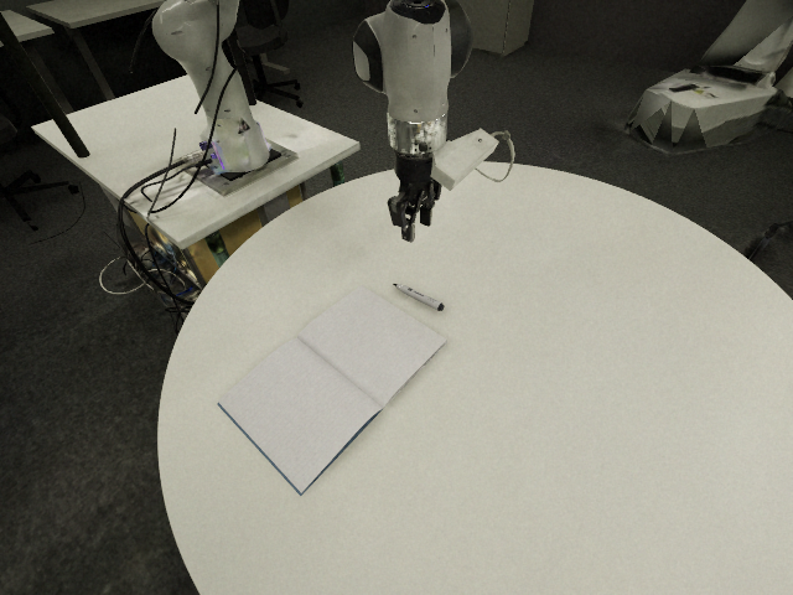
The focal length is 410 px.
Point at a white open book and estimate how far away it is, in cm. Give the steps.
Pixel: (285, 419)
Endpoints: (257, 449), (398, 308)
Size in pixels = √((398 − 257)² + (449 − 308)²) = 199 px
Actual size ≈ 35.1 cm
Distance from the camera = focal length × actual size / size in pixels = 410 × 35.1 / 199 = 72.3 cm
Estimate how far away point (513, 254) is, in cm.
91.6
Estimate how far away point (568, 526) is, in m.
0.55
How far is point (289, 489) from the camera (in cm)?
59.8
